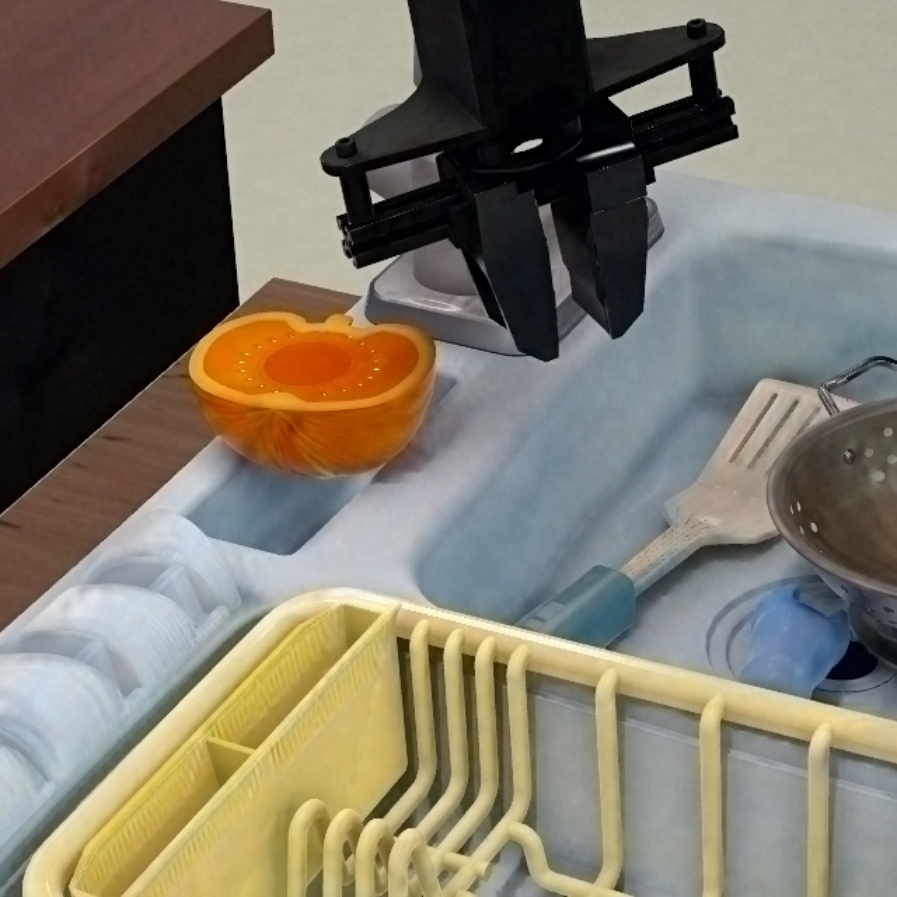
The width of the orange pumpkin at (251, 398) is 0.058 m.
The estimated distance from the yellow dish rack at (317, 697) to the orange pumpkin at (251, 398) is 0.101 m.
